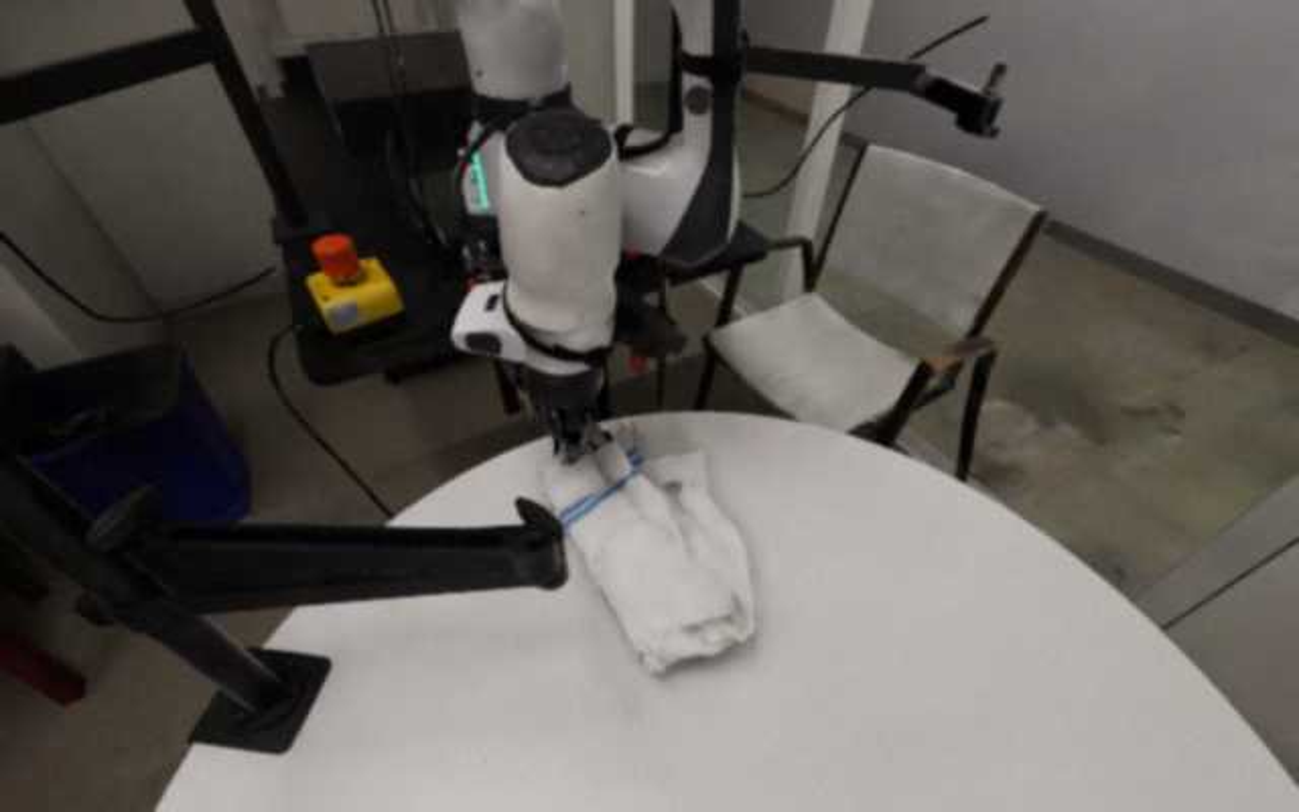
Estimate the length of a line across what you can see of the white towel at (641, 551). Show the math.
Actual size: about 14.9 cm
Opposite edges: (592, 576), (722, 511)
Apparent size = sqrt((722 - 592)^2 + (576 - 511)^2) = 145 px
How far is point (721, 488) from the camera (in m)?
0.66
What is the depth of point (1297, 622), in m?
0.97
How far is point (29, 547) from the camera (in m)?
0.29
